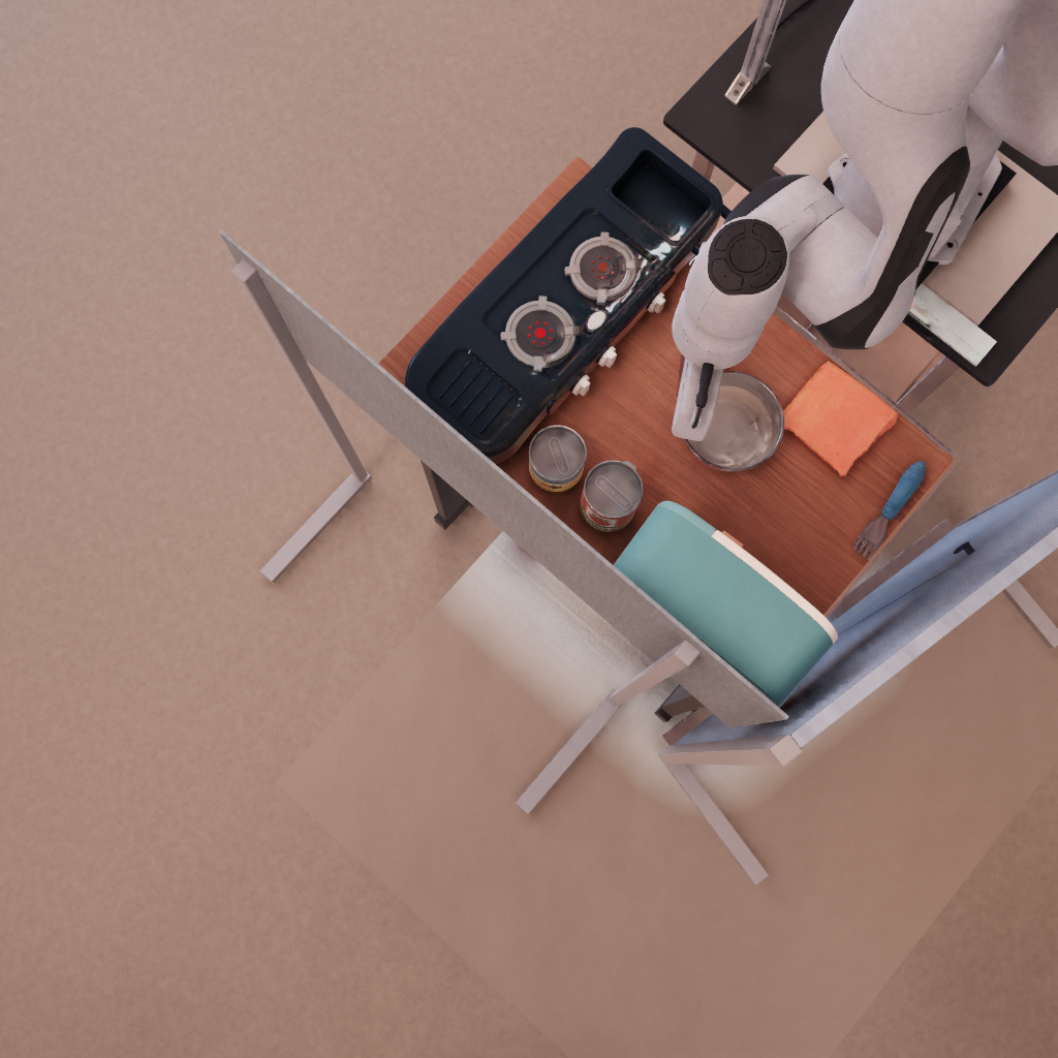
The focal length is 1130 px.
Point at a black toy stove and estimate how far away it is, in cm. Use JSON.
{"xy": [529, 297], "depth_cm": 133.6}
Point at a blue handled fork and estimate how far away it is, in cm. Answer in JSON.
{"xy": [907, 486], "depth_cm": 131.6}
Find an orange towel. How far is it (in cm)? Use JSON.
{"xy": [834, 410], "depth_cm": 134.5}
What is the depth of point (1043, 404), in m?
2.109
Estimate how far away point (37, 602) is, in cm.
202.3
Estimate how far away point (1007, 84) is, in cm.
99.9
